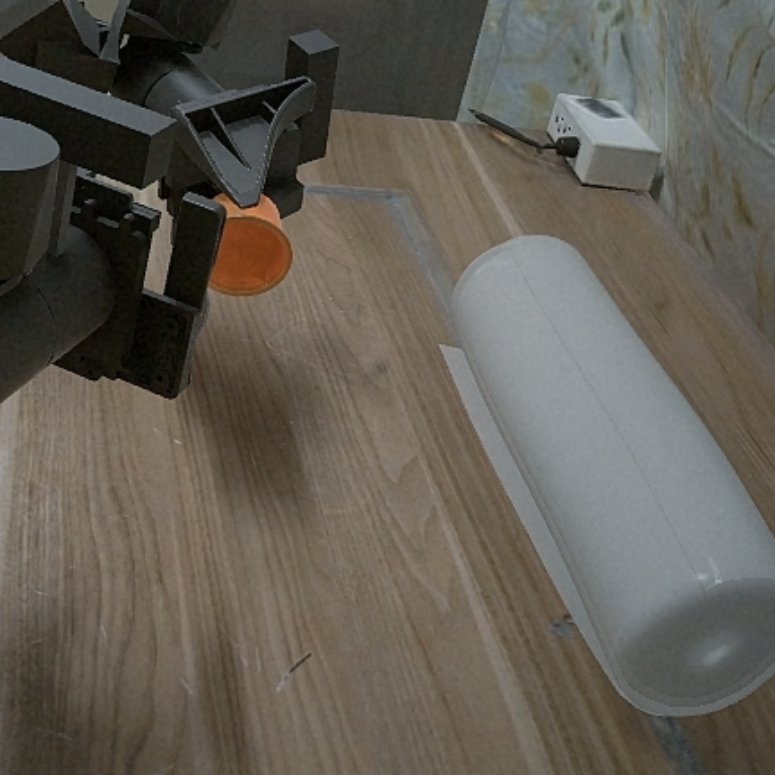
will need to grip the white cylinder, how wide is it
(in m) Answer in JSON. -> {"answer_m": 0.13}
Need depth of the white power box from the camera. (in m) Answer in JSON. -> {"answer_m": 1.47}
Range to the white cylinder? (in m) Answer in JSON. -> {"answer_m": 1.02}
